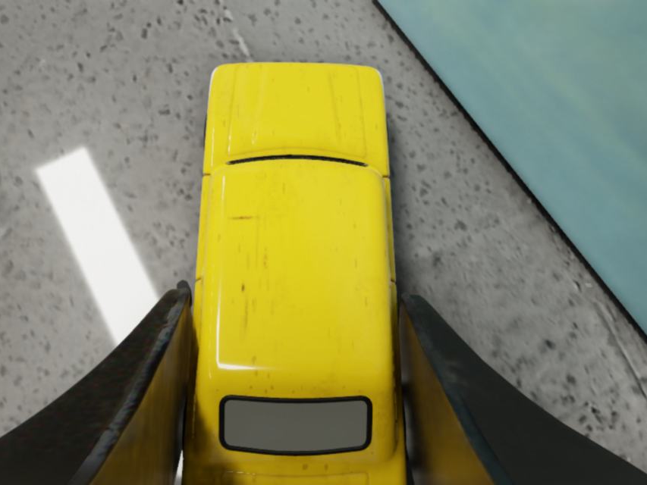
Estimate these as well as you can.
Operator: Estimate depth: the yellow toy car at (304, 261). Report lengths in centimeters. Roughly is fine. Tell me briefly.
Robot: About 10 cm from the camera.
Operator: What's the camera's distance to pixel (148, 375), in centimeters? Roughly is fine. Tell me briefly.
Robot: Pixel (148, 375) sits about 9 cm away.
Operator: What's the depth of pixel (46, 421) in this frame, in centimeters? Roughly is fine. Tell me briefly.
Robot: 7 cm.
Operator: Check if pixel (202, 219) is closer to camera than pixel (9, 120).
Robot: yes
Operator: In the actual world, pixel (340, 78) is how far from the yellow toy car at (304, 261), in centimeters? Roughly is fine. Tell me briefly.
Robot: Best guess: 5 cm.
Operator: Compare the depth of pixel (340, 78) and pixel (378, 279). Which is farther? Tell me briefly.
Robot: It would be pixel (340, 78).
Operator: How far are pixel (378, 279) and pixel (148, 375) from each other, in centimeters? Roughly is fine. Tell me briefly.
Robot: Around 4 cm, point to point.
